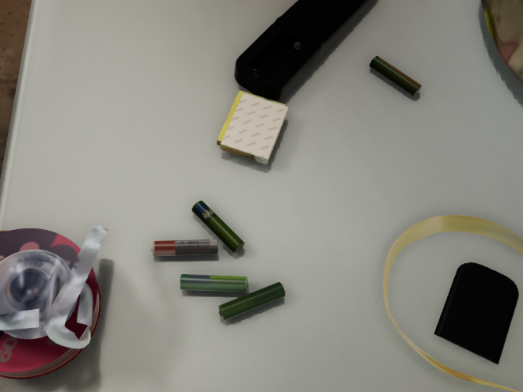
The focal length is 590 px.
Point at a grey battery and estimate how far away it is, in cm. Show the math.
Pixel: (197, 247)
Edge pixels: (151, 248), (217, 246)
Size in pixels = sqrt((217 - 151)^2 + (248 - 246)^2) = 66 px
Physical size ≈ 4.4 cm
Distance = focal length * physical size / size in pixels = 590 * 4.4 / 66 = 39.3 cm
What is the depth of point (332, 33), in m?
0.47
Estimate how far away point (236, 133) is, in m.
0.43
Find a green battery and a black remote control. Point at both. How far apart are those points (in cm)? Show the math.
Green battery: at (206, 212), depth ≈ 40.5 cm
Black remote control: at (278, 73), depth ≈ 45.1 cm
Gap across the image ≈ 12.0 cm
Depth gap = 45.1 - 40.5 = 4.6 cm
Distance = sqrt(gap across the image^2 + depth gap^2) = sqrt(12.0^2 + 4.6^2) = 12.9 cm
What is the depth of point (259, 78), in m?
0.45
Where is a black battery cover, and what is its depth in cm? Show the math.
Pixel: (483, 288)
Edge pixels: (446, 299), (511, 322)
Size in pixels = sqrt((511 - 446)^2 + (322 - 299)^2) = 69 px
Physical size ≈ 4.3 cm
Distance = focal length * physical size / size in pixels = 590 * 4.3 / 69 = 36.8 cm
